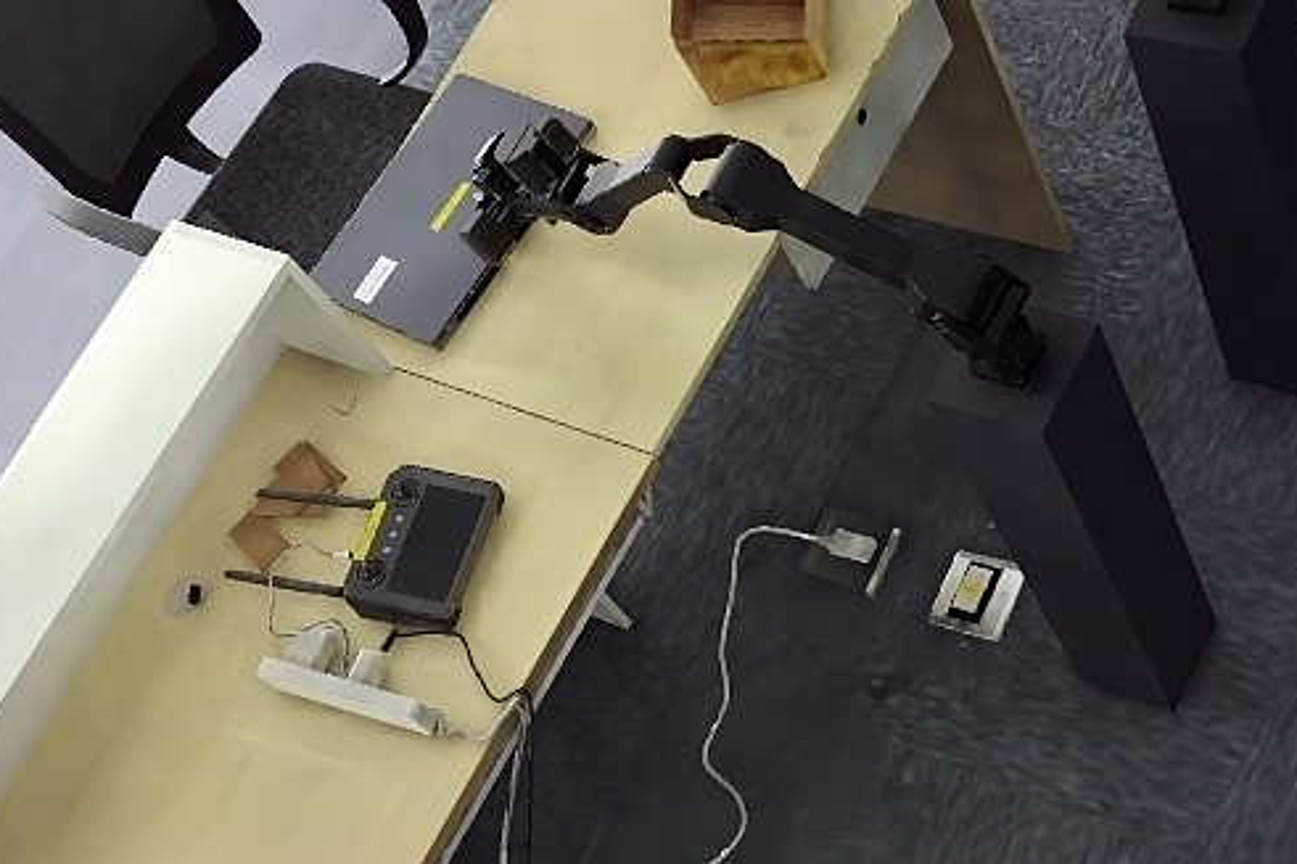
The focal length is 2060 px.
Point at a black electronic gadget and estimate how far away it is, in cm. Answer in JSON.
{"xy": [423, 540], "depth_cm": 235.5}
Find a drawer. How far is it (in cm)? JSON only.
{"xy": [865, 144], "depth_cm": 251.4}
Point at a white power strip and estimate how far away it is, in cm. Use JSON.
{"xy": [355, 693], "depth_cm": 228.9}
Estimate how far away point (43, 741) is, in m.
2.508
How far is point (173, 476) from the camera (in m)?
2.566
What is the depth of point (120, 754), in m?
2.451
